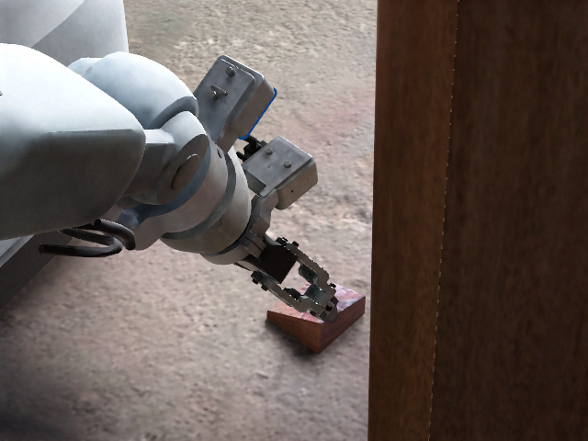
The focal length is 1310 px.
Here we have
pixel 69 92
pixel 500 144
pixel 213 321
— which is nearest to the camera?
pixel 500 144

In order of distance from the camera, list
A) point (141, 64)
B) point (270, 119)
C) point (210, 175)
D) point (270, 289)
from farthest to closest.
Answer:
point (270, 119) → point (270, 289) → point (210, 175) → point (141, 64)

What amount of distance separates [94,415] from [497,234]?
25.36 inches

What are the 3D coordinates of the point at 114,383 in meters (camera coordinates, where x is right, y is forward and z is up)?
(-0.148, 1.080, -0.134)

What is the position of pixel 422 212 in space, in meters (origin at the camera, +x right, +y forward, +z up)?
(0.047, 0.482, 0.003)

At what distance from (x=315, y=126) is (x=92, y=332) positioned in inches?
13.73

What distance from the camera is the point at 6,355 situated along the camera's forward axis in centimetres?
110.6

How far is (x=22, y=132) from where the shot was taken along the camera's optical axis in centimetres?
61.5

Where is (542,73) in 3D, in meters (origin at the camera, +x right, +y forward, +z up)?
(0.080, 0.424, 0.048)

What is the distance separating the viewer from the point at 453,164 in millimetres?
463

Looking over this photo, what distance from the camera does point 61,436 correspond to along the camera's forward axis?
1039 millimetres

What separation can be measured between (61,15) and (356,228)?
0.343 metres

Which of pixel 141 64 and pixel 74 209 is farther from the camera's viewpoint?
pixel 141 64

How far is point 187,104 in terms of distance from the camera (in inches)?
31.99

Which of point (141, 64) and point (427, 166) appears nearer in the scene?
point (427, 166)

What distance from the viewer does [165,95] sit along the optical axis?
795 millimetres

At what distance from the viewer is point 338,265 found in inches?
46.56

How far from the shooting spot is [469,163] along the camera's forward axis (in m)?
0.460

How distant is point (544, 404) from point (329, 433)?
53.2cm

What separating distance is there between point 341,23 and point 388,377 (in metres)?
0.976

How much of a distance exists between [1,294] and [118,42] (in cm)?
23.9

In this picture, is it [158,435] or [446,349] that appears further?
[158,435]

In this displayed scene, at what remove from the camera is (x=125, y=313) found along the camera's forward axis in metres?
1.140
